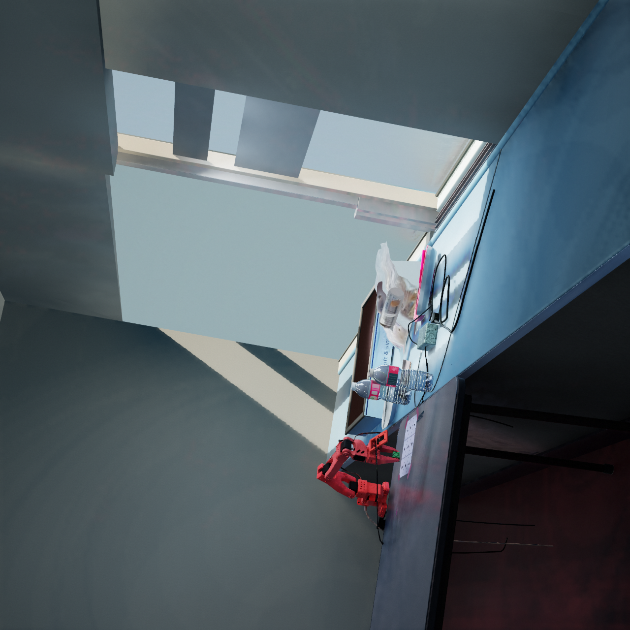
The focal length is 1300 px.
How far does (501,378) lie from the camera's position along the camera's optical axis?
11.937ft

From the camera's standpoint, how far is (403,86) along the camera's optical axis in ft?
11.116

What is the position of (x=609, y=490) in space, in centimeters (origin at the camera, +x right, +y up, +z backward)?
(96.0, -57.5, -425.8)

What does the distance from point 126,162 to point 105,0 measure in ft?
4.114

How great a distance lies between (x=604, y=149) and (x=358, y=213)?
1934mm

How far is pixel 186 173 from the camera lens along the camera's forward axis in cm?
441.7

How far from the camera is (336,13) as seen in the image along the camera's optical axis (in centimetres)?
304.8

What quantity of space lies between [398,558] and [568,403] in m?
0.675

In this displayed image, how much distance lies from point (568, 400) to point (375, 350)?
4.062 ft

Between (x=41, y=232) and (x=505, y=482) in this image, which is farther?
(x=505, y=482)

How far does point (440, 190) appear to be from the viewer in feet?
14.377

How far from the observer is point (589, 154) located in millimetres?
2690

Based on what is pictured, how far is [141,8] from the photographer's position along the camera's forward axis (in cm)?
318.3

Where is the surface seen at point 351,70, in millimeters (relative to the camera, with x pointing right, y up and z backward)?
(93, 627, -3339)

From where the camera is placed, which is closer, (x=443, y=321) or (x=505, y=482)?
(x=443, y=321)

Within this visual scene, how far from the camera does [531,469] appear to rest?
5.120 m

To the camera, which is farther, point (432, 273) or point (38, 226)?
point (38, 226)
